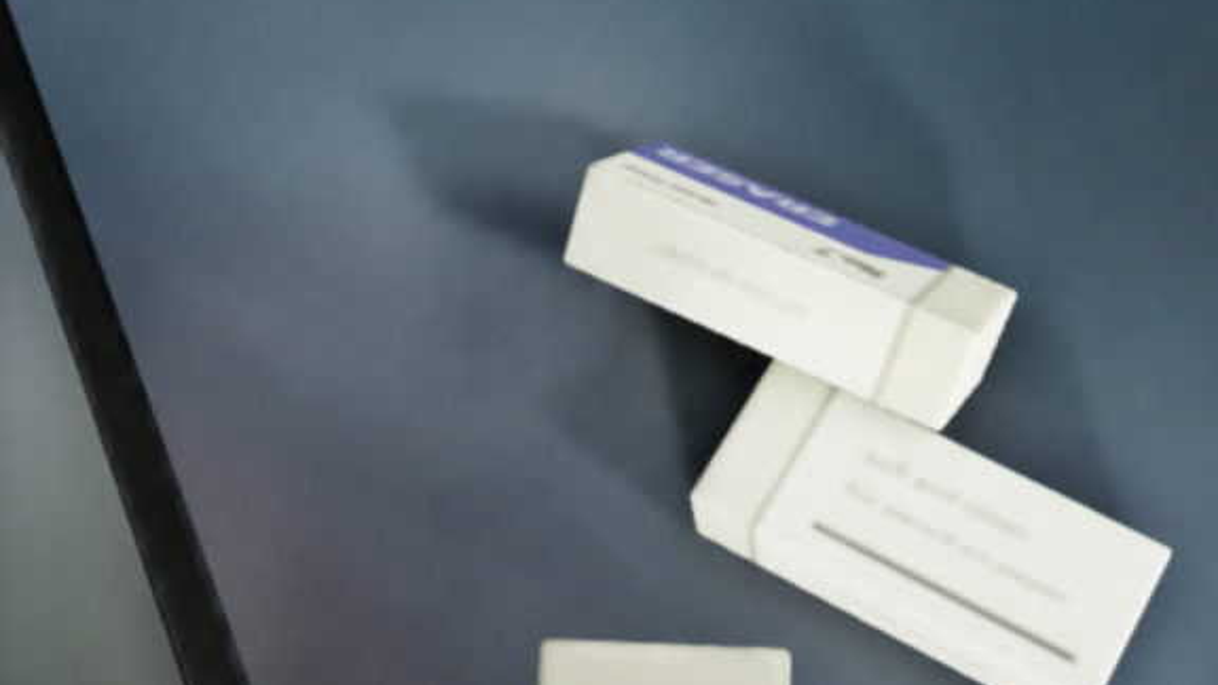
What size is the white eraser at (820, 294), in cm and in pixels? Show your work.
Actual size ≈ 4.3 cm
Opposite edges: (581, 192), (986, 365)
Size in pixels = sqrt((986 - 581)^2 + (365 - 192)^2) = 440 px
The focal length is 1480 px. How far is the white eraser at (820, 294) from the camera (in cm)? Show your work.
Depth = focal length * actual size / size in pixels = 1480 * 4.3 / 440 = 14.5 cm
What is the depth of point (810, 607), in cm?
14.7
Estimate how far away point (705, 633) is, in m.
0.147
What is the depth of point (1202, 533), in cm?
14.7
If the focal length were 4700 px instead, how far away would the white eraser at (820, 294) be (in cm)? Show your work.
Depth = focal length * actual size / size in pixels = 4700 * 4.3 / 440 = 45.9 cm
